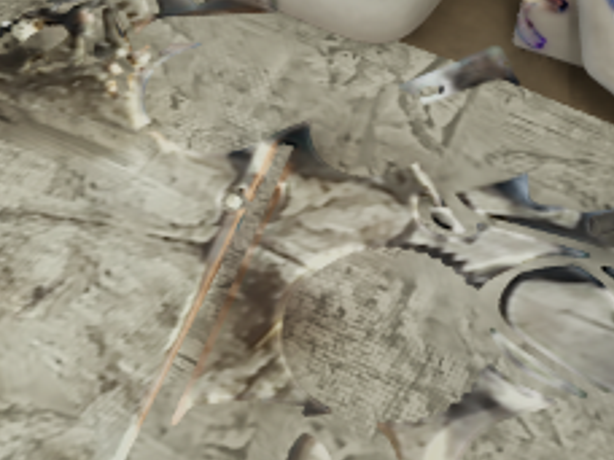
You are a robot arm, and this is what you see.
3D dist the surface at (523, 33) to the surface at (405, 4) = 2 inches.
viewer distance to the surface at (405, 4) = 20 inches.
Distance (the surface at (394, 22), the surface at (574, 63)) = 4 inches.
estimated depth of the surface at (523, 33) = 20 inches.
